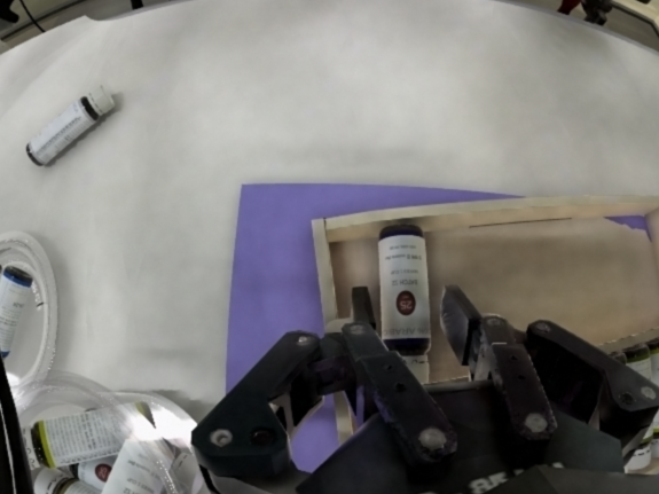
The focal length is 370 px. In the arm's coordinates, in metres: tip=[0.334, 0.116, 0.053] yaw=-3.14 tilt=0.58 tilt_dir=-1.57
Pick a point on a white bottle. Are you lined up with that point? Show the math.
White bottle: pixel (395, 256)
Where the gripper would land: (395, 309)
Offset right in the image ≈ -0.002 m
Offset up in the image ≈ 0.024 m
Image right, in the arm's axes = (cos(yaw), sin(yaw)) = (cos(-3.14), sin(-3.14)) = (-1.000, -0.002)
Image up, in the arm's axes = (-sin(yaw), cos(yaw)) = (0.002, -1.000)
Move = offset right × image right + offset up × image up = -0.002 × (-1.000, -0.002) + 0.024 × (0.002, -1.000) = (0.002, -0.024) m
Target = tip + move = (0.334, 0.116) + (0.002, -0.024) = (0.336, 0.092) m
Distance to move = √(0.002² + (-0.024)²) = 0.024 m
Lined up (within 0.02 m)? 0.024 ≥ 0.02, so no
